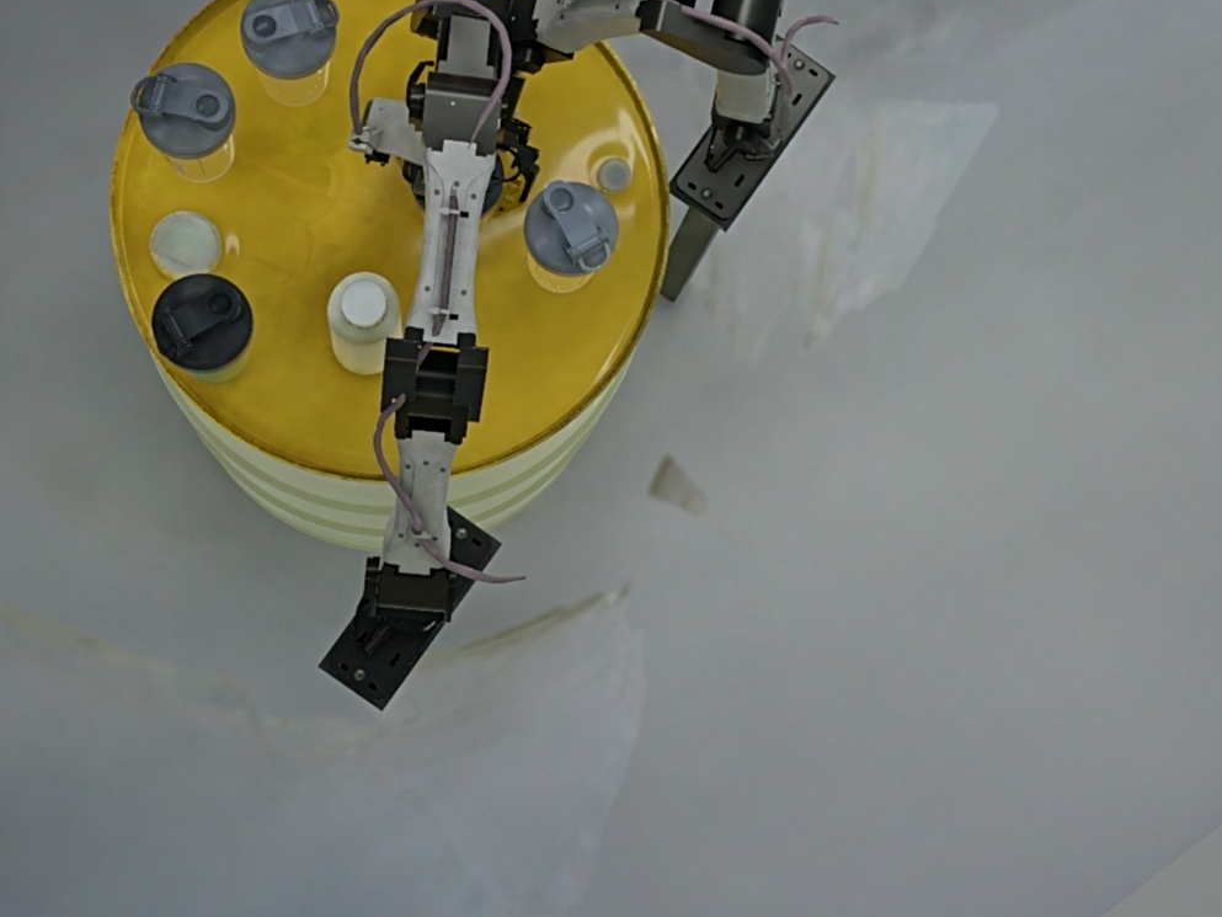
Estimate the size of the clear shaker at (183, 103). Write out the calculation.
Actual span ~ 9.4 cm
Edge pixels: (165, 67), (209, 154)
Span in pixels = sqrt((209 - 165)**2 + (154 - 67)**2) = 97 px
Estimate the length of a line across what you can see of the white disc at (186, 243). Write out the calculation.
Actual span ~ 7.2 cm
Edge pixels: (150, 250), (220, 237)
Span in pixels = sqrt((220 - 150)**2 + (250 - 237)**2) = 71 px
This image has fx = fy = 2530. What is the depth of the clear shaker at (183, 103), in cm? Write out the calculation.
Depth = focal length * actual span / span in pixels = 2530 * 9.4 / 97 = 245.2 cm
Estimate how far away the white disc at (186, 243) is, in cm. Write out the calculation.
Depth = focal length * actual span / span in pixels = 2530 * 7.2 / 71 = 256.6 cm
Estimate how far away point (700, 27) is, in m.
2.293
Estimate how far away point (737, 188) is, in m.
2.692
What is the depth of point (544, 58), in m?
2.473
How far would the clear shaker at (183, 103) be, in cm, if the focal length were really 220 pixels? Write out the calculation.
Depth = focal length * actual span / span in pixels = 220 * 9.4 / 97 = 21.3 cm
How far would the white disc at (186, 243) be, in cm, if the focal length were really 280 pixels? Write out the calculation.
Depth = focal length * actual span / span in pixels = 280 * 7.2 / 71 = 28.4 cm
